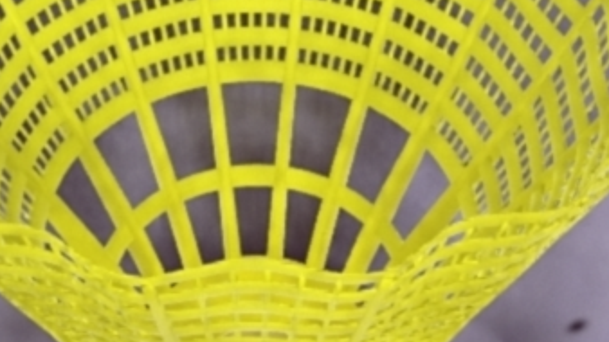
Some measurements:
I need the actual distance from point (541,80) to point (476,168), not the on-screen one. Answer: 0.010m.
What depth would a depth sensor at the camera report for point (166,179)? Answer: 0.131m.
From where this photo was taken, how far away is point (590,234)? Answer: 0.148m.
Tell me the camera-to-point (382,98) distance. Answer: 0.128m.
